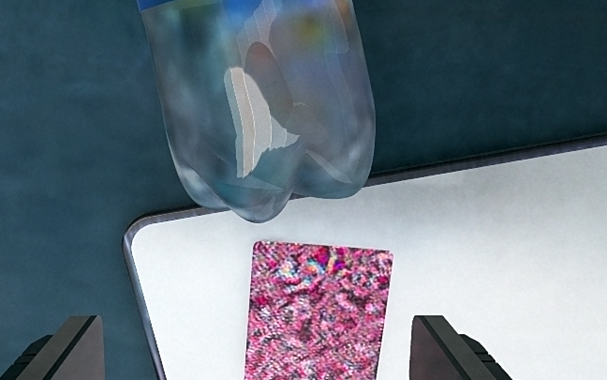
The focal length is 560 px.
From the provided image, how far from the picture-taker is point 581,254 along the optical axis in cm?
23.4

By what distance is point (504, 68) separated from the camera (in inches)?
8.52

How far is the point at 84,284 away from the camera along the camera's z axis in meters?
0.23

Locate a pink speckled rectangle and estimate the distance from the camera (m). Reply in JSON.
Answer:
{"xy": [293, 301], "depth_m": 0.229}

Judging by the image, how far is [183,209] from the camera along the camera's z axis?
21.7 centimetres

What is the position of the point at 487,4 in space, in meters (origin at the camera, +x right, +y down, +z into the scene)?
(0.067, -0.067, 0.209)

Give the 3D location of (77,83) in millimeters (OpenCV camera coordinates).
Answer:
(-84, -39, 206)

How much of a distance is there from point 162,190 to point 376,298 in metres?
0.10

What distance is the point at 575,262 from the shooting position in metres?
0.23

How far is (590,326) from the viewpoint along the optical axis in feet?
0.80

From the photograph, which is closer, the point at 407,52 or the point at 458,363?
the point at 458,363

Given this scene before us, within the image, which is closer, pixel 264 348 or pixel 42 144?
pixel 42 144

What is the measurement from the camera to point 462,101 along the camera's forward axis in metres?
0.22

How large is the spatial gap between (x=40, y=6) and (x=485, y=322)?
0.21 meters

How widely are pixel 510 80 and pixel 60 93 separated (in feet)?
0.55

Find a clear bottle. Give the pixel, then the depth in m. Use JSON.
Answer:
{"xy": [237, 57], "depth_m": 0.146}

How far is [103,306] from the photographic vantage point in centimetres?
23.2

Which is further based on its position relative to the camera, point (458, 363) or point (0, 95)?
point (0, 95)

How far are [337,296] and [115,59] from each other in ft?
0.41
